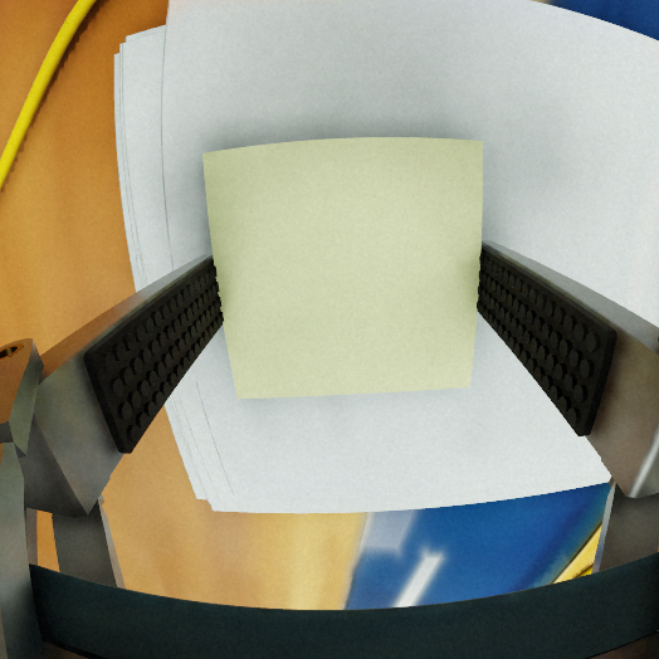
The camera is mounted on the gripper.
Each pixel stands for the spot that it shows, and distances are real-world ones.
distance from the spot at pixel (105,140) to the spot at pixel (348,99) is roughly 91 mm
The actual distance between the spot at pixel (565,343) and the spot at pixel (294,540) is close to 185 mm.
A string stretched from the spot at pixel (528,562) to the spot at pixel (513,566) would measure 11 mm.
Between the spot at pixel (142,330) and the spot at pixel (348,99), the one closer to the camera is the spot at pixel (142,330).
